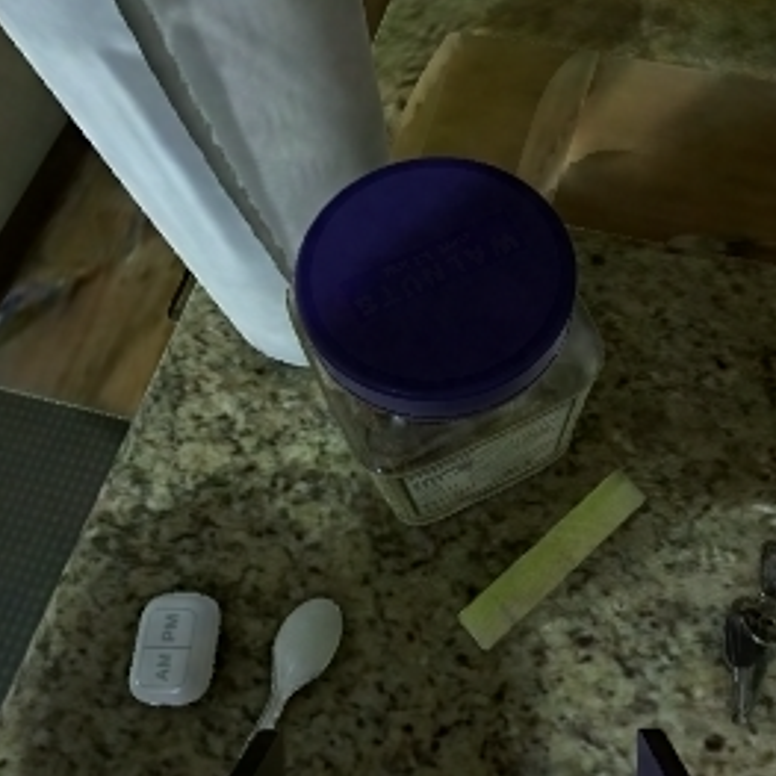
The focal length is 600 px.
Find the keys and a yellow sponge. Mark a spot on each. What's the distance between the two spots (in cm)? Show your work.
Keys: at (762, 644), depth ≈ 33.5 cm
Yellow sponge: at (570, 550), depth ≈ 30.5 cm
Offset across the image ≈ 12.7 cm
Depth offset = 33.5 - 30.5 = 3.0 cm
Distance = sqrt(offset across the image^2 + depth offset^2) = sqrt(12.7^2 + 3.0^2) = 13.0 cm
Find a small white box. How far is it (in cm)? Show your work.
Pixel: (163, 638)
Edge pixels: (135, 641), (214, 656)
Span in pixels = sqrt((214 - 135)^2 + (656 - 641)^2) = 80 px
Real span ≈ 4.5 cm
Distance from the camera = focal length * real span / span in pixels = 600 * 4.5 / 80 = 33.8 cm
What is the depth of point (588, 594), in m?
0.362
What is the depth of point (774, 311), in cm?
42.4
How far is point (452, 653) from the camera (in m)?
0.353
